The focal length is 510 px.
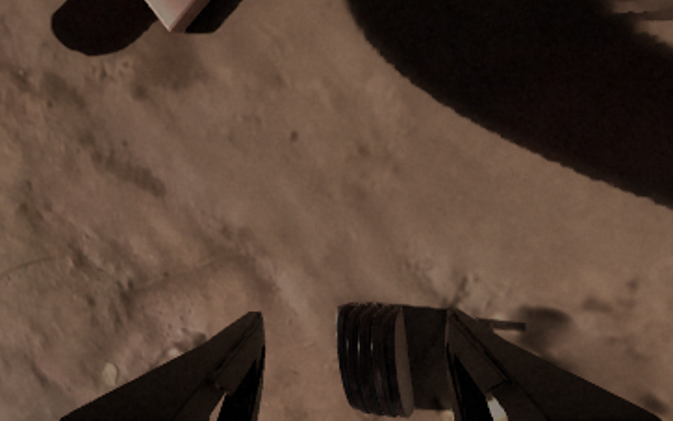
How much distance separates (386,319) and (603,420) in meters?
0.23

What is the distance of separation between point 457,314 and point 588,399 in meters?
0.06

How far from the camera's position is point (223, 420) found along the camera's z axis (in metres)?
0.15

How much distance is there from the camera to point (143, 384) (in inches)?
4.24

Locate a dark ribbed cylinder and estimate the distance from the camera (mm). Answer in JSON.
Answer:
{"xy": [366, 355], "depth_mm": 295}

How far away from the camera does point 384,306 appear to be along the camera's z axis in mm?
323

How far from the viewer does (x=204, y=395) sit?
4.33 inches

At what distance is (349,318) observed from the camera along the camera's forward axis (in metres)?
0.31

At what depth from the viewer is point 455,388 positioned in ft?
0.50

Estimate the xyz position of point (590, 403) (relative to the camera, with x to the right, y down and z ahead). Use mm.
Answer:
(48, 37, 96)

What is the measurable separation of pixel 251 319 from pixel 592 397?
0.313 feet

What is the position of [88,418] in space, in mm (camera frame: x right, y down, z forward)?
(-44, 37, 94)

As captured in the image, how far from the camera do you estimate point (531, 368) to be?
11.3cm

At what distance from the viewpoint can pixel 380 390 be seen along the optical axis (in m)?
0.30
